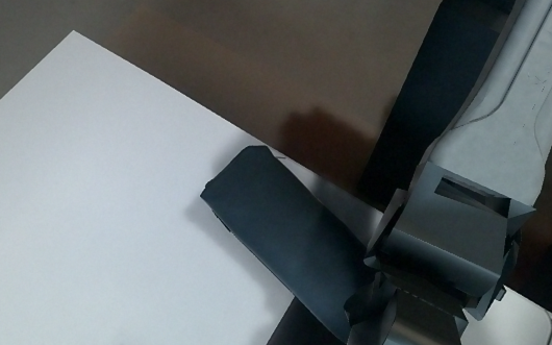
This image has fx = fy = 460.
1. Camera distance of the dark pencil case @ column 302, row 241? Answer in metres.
Around 0.40 m.
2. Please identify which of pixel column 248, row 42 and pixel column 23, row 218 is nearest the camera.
Pixel column 23, row 218.
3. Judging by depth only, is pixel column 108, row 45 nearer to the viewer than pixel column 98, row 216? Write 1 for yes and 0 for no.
0
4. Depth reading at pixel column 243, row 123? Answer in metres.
Around 1.39 m.
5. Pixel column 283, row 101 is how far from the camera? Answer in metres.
Around 1.42 m.
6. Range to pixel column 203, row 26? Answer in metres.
Around 1.54 m.
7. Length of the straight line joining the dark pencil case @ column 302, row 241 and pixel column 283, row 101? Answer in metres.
Around 1.06 m.
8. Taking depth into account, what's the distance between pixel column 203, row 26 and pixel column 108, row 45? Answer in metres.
Around 0.31 m.
